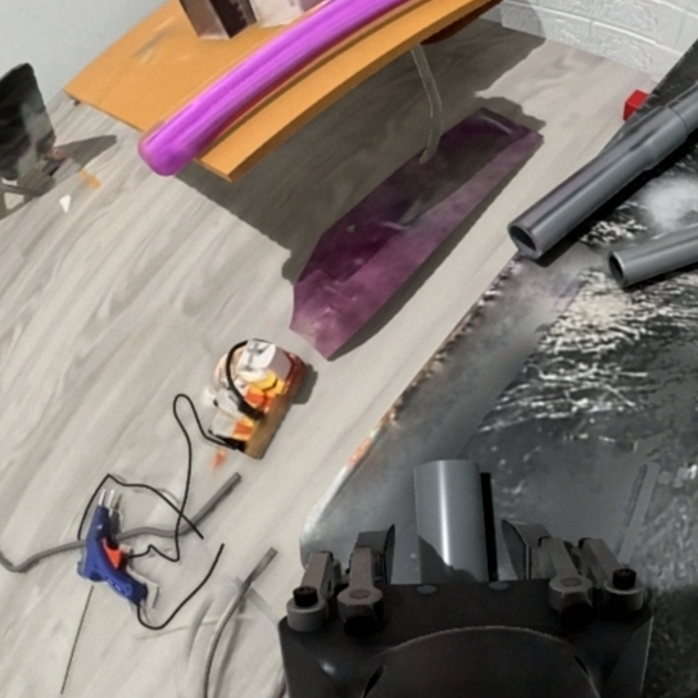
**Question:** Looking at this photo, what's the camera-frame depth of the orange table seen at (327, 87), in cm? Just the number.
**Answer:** 46.3

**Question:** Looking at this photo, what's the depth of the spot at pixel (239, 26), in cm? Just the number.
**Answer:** 58.2

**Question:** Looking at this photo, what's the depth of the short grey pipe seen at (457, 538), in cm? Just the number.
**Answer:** 22.0

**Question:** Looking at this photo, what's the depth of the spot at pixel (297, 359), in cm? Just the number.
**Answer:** 60.7

